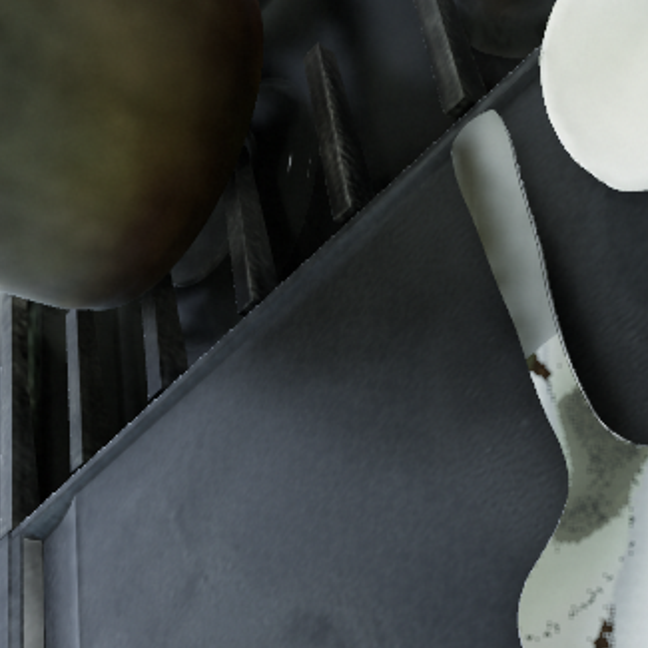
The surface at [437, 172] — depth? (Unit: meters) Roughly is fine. Close to 0.41 meters.
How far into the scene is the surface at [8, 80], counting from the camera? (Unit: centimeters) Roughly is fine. It's about 44 centimeters away.
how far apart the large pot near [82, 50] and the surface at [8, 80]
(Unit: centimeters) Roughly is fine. Best guess: 3 centimeters.
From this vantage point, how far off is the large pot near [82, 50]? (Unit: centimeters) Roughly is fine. Somewhere near 46 centimeters.
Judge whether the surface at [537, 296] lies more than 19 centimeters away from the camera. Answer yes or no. yes
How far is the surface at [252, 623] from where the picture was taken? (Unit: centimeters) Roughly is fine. I'd estimate 42 centimeters.
